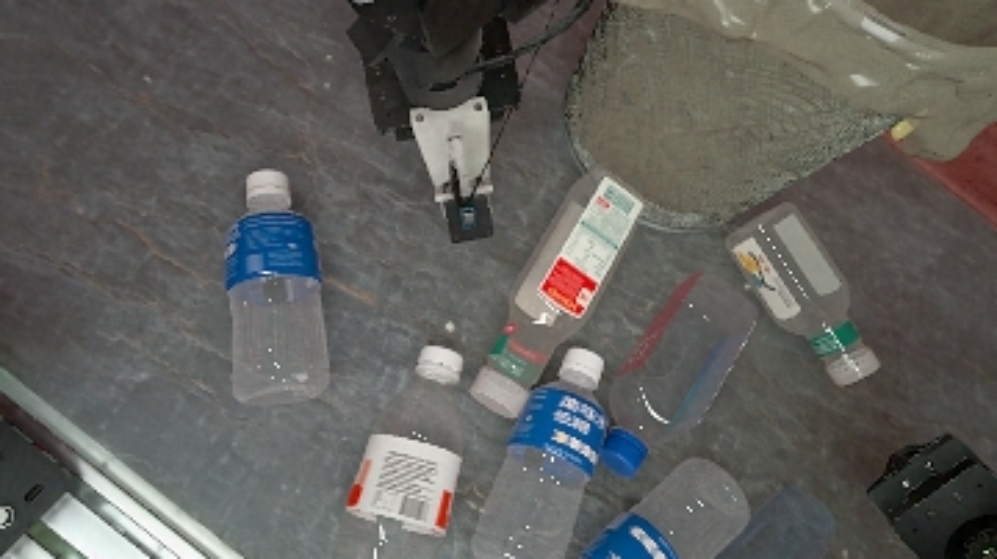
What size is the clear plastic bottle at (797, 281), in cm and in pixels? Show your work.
Physical size ≈ 14.4 cm
Edge pixels: (755, 218), (850, 360)
Size in pixels = √((850 − 755)² + (360 − 218)²) = 171 px
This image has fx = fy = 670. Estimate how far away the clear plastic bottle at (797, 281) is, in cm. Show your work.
Depth = focal length × physical size ÷ size in pixels = 670 × 14.4 ÷ 171 = 56.4 cm
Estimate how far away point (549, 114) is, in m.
0.627
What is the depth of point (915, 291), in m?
0.676
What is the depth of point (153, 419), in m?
0.439
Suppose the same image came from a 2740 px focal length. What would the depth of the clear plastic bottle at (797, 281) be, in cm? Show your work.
Depth = focal length × physical size ÷ size in pixels = 2740 × 14.4 ÷ 171 = 230.7 cm
